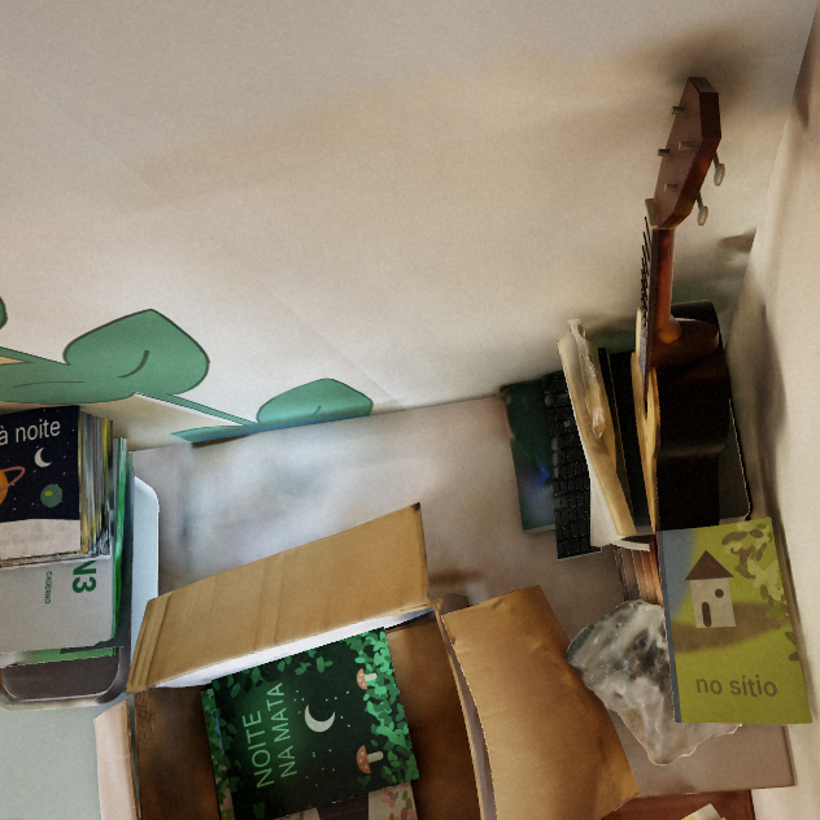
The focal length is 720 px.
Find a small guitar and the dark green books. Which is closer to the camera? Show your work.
Small guitar: pixel (684, 339), depth: about 66.4 cm
Dark green books: pixel (330, 727), depth: about 100.2 cm
Compare the depths: 66.4 < 100.2
Closer to the camera: small guitar
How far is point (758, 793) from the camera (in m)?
1.35
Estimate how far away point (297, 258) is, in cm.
66.5
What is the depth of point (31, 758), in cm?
105.7
